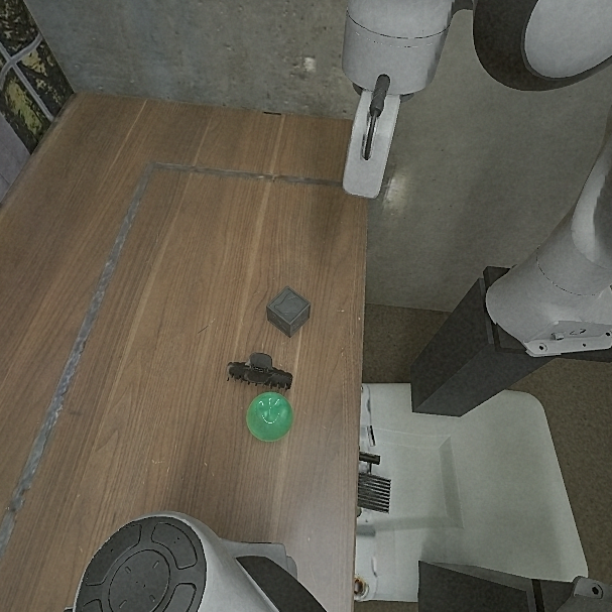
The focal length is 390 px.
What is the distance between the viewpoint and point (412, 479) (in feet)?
3.495

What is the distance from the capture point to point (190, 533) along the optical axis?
0.228 metres

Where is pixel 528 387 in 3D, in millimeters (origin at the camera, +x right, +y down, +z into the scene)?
(891, 327, 1547)

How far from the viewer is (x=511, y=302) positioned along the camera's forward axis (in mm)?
653

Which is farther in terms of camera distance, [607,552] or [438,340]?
[607,552]

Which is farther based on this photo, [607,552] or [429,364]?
[607,552]

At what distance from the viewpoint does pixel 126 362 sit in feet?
2.122

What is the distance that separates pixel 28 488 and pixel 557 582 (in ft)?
2.373

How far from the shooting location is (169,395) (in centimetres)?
62.3

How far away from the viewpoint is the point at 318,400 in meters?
0.627

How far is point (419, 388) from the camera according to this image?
1.071m

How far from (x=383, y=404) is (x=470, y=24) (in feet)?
3.045

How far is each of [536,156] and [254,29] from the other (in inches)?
29.96

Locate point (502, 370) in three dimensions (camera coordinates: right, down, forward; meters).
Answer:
(0.403, 0.132, 0.793)

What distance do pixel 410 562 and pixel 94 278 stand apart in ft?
3.142

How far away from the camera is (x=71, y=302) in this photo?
0.696 m

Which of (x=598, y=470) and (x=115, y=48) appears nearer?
(x=115, y=48)
